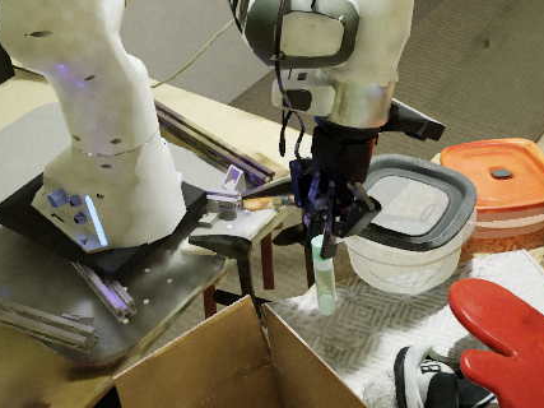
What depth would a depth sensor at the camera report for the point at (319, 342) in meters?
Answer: Along the camera's viewing axis, the point at (319, 342) is 1.07 meters out.
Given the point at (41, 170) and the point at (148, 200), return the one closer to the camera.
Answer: Of the point at (41, 170) and the point at (148, 200), the camera is closer to the point at (148, 200).
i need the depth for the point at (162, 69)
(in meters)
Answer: The z-distance from the camera to the point at (162, 69) is 2.71 meters.
